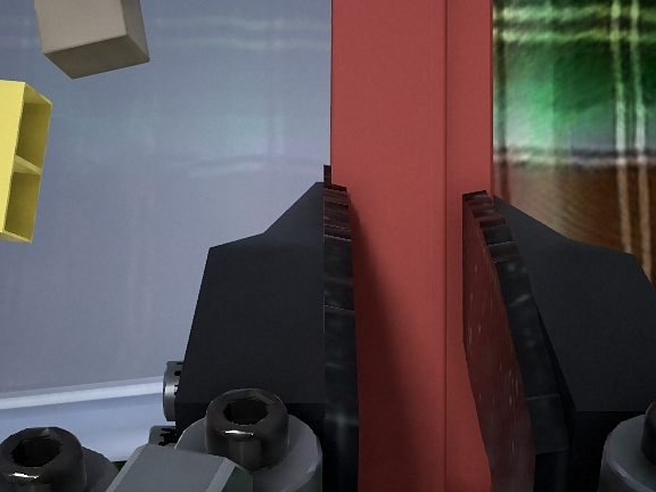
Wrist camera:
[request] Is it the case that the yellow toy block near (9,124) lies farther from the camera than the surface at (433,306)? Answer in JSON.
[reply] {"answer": true}
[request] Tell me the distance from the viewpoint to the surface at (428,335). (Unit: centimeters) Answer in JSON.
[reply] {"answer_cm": 11.7}
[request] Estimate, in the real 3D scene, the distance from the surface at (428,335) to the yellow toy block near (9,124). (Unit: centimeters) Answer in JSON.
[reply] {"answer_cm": 21.6}
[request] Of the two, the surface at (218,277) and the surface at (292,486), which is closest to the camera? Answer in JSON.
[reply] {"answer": "surface at (292,486)"}
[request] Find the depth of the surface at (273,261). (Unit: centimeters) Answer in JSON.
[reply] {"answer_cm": 9.6}
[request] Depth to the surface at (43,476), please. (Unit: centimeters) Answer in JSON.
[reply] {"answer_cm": 6.1}
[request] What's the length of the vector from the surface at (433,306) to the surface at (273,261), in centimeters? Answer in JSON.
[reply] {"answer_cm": 2.8}
